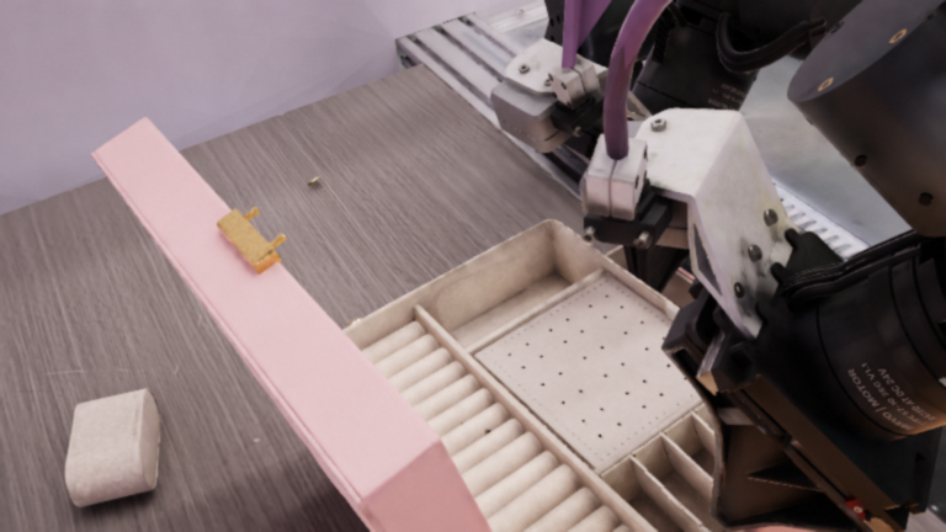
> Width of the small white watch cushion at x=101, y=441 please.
2.3 inches
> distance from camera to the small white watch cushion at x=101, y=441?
22.1 inches
